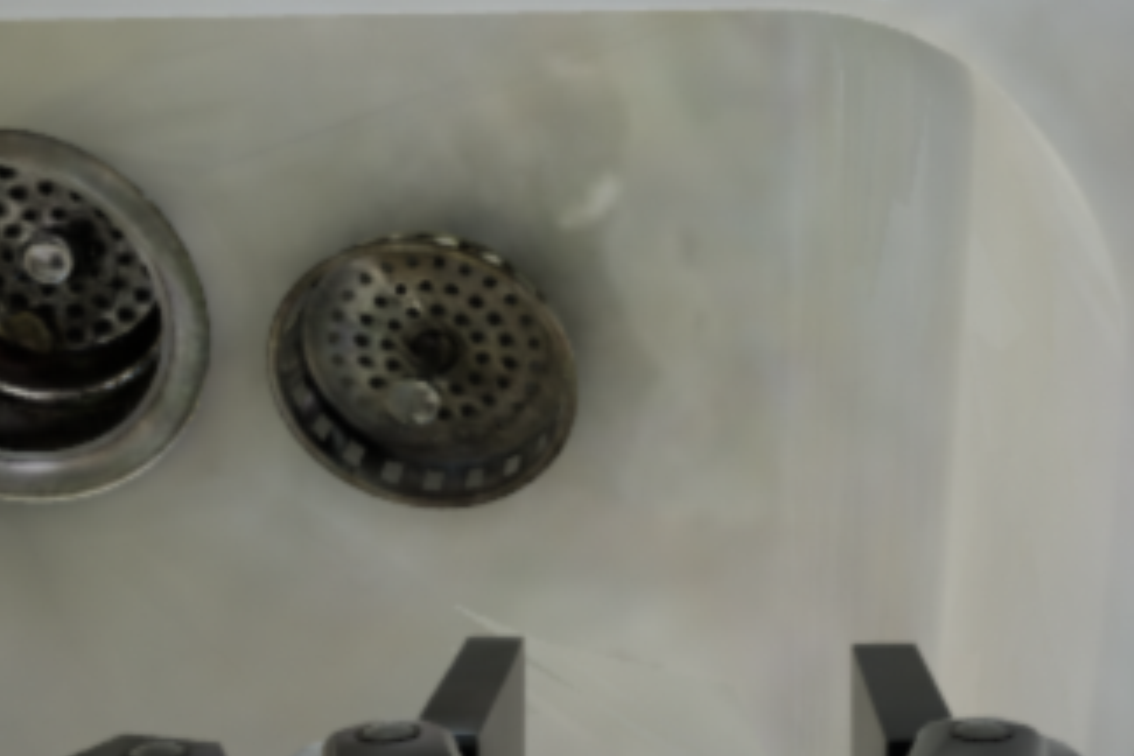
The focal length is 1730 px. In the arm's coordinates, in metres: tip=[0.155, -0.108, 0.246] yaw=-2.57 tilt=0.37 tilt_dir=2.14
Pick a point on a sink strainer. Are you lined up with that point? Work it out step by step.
Sink strainer: at (456, 369)
Going straight down, the gripper lands at: (692, 56)
Gap right in the image ≈ -0.064 m
Gap up in the image ≈ -0.083 m
Image right, in the arm's axes = (cos(yaw), sin(yaw)) = (cos(-2.57), sin(-2.57)) = (-0.841, -0.541)
Image up, in the arm's axes = (-sin(yaw), cos(yaw)) = (0.541, -0.841)
Move = gap right × image right + gap up × image up = -0.064 × (-0.841, -0.541) + (-0.083) × (0.541, -0.841) = (0.009, 0.104) m
Goal = tip + move = (0.155, -0.108) + (0.009, 0.104) = (0.164, -0.004) m
Distance to move = √(0.009² + 0.104²) = 0.104 m
Lined up (within 0.02 m)? 0.104 ≥ 0.02, so no
